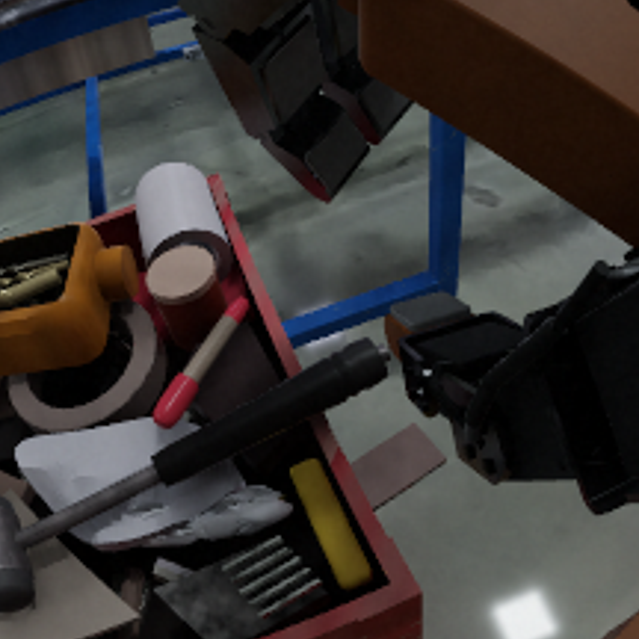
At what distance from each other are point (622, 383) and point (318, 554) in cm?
27.0

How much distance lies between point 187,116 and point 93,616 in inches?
74.38

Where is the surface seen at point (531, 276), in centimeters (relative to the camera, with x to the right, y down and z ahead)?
(47.0, -9.3, 127.6)

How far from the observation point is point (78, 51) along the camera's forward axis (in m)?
0.587

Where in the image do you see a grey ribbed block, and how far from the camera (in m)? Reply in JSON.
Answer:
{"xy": [226, 596], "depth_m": 0.260}

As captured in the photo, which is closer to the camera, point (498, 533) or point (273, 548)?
point (273, 548)

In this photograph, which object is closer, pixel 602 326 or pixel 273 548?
pixel 602 326

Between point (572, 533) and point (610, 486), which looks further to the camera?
point (572, 533)

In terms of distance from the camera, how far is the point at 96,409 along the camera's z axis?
0.330m

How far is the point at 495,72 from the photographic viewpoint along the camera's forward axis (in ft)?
0.301

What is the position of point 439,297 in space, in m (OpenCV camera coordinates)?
(0.042, -0.008, 0.210)

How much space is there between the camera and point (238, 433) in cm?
28.4

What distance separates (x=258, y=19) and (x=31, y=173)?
198.8 cm

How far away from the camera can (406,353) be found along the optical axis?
180 millimetres

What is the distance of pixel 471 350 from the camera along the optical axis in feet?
0.533

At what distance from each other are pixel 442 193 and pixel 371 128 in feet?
2.115

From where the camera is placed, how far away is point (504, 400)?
12.2 cm

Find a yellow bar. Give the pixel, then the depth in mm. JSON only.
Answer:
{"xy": [347, 563], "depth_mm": 269}

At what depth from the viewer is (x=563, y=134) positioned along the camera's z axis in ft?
0.307
